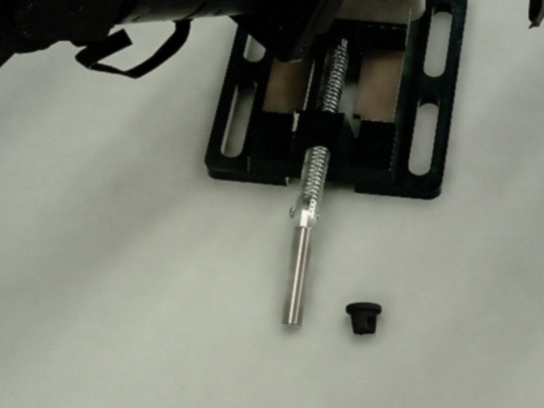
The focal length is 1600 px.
Please give distance of pixel (131, 296) from the black bench vise at (346, 157).
(1) 14.0 cm (2) 132.7 cm (3) 62.7 cm (4) 29.7 cm
(1) 14.0 cm
Straight-line distance, pixel (267, 252) to pixel (213, 190)?
(1) 1.8 cm (2) 3.1 cm (3) 1.0 cm (4) 5.4 cm
(4) 5.4 cm
Depth reading at the black bench vise at (346, 157)?
(1) 27.0 cm (2) 87.6 cm (3) 48.6 cm (4) 157.9 cm
(2) 87.6 cm
Say the depth of pixel (213, 190).
(1) 48.4 cm (2) 170.4 cm (3) 90.8 cm (4) 25.8 cm
(3) 90.8 cm
So how far away from us is pixel (69, 242) in this picture?
(1) 44.1 cm (2) 21.8 cm (3) 89.4 cm (4) 10.8 cm
(3) 89.4 cm
